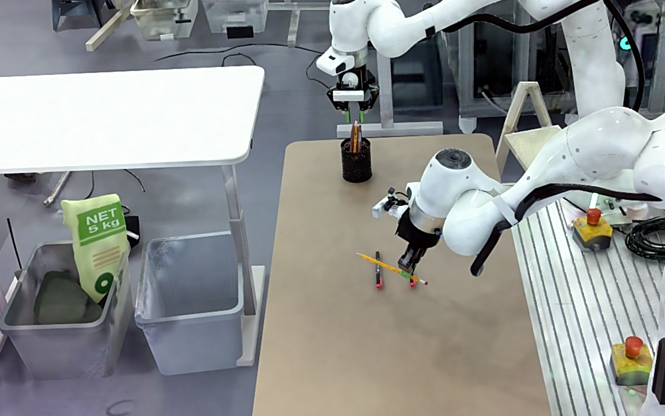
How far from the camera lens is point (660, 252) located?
2400 mm

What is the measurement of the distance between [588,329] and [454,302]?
348 millimetres

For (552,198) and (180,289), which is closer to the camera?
(552,198)

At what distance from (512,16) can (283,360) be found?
2598 mm

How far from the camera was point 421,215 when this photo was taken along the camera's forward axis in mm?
1889

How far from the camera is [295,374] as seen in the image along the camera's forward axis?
6.498 feet

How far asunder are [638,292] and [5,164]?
1817 millimetres

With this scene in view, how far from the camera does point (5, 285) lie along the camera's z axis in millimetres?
3724

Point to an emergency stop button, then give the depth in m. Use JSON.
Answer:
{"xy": [594, 235], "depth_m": 2.422}

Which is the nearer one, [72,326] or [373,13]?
[373,13]

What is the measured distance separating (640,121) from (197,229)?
259.7cm

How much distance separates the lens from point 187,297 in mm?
3545

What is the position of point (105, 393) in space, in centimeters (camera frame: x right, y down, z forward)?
(-78.1, 63.5, 320.4)

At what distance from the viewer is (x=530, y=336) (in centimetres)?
202.6

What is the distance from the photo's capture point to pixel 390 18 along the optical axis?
2170 mm

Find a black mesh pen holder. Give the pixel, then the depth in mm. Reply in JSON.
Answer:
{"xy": [348, 163], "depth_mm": 2528}

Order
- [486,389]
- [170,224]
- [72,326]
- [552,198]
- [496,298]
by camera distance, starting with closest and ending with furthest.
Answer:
[552,198] < [486,389] < [496,298] < [72,326] < [170,224]

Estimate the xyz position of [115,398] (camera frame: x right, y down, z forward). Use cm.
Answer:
(-74.1, 64.9, 318.1)

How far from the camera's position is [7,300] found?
3.584m
